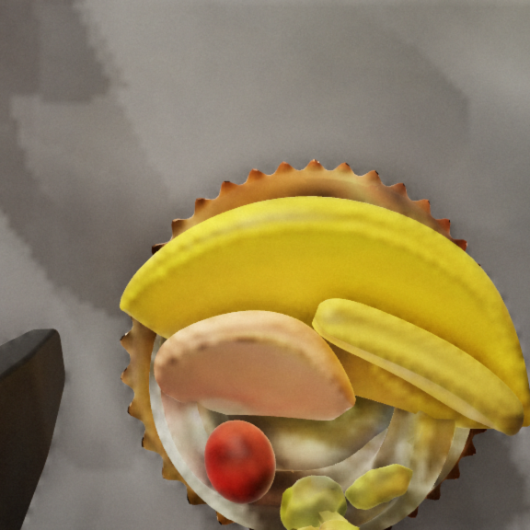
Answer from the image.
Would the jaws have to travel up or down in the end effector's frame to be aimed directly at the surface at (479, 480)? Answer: You'd move down.
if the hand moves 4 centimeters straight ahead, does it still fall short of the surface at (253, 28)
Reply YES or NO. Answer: YES
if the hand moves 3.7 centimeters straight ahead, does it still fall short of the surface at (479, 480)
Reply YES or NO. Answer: NO
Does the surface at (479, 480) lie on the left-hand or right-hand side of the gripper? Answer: That's right.
